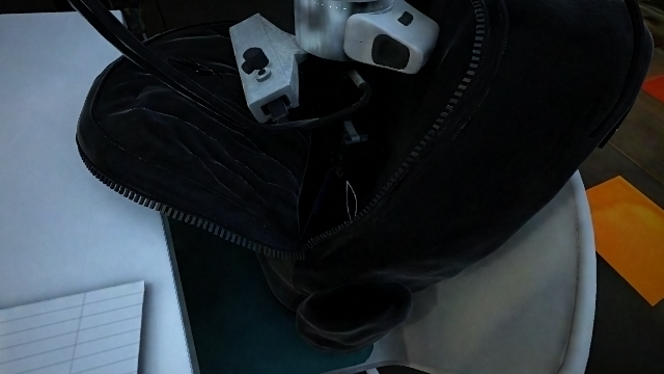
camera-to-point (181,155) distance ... 18.5 cm
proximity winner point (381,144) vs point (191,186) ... point (191,186)
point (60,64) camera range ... 29.3 cm
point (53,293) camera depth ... 17.0 cm
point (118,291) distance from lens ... 17.0 cm
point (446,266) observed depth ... 21.1 cm
